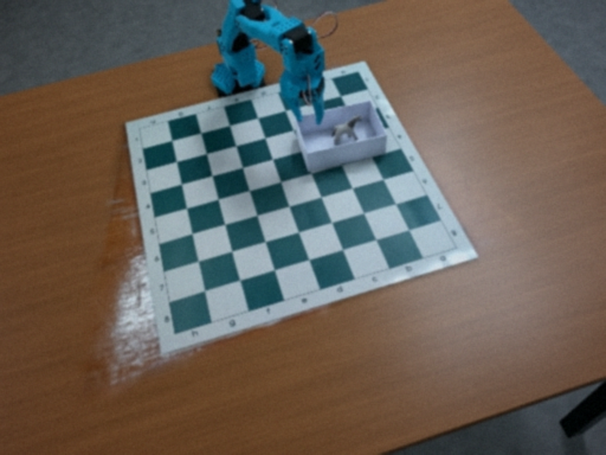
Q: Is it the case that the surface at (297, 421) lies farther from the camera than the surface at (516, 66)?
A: No.
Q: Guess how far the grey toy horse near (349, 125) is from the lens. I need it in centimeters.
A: 97.5 cm.
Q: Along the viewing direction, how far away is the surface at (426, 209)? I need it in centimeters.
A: 91.4 cm.
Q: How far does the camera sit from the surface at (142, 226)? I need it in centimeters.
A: 93.6 cm.
